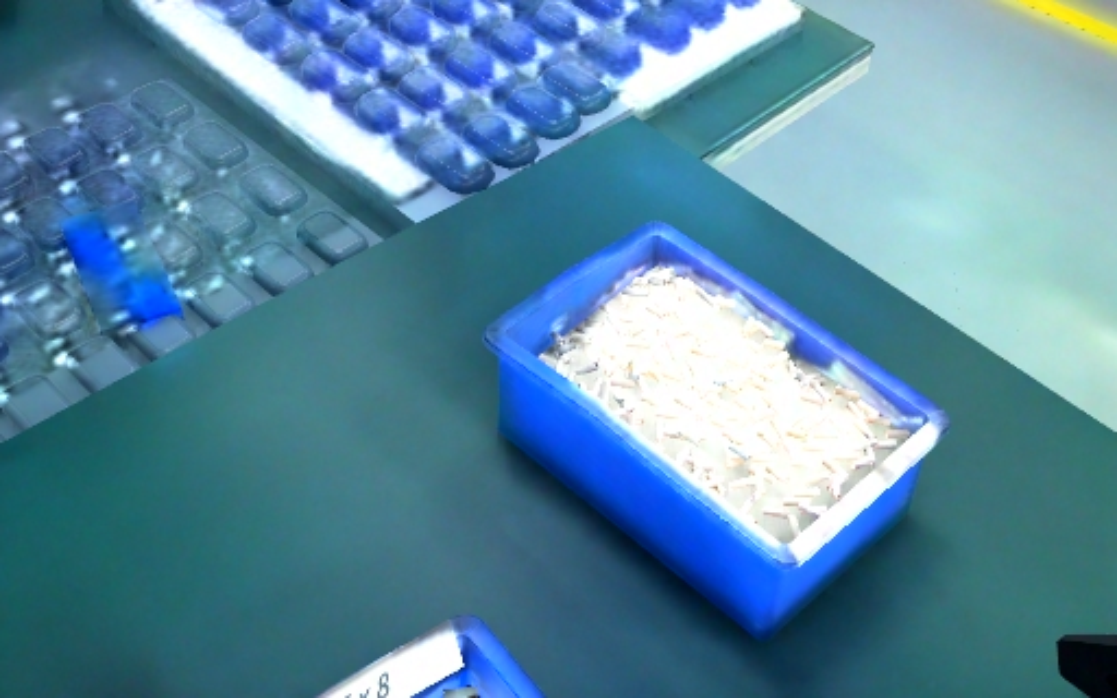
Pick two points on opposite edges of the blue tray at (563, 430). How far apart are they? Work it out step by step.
True span ≈ 17.4 cm
Edges: (549, 282), (874, 544)
Span in the image = sqrt((874 - 549)^2 + (544 - 282)^2) = 417 px
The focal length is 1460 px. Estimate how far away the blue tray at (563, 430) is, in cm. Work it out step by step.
Depth = focal length * true span / span in the image = 1460 * 17.4 / 417 = 60.9 cm
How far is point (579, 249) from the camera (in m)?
0.74
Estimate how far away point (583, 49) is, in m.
0.92
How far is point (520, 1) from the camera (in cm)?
95.0
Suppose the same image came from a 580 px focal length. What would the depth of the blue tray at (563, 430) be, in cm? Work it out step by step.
Depth = focal length * true span / span in the image = 580 * 17.4 / 417 = 24.2 cm
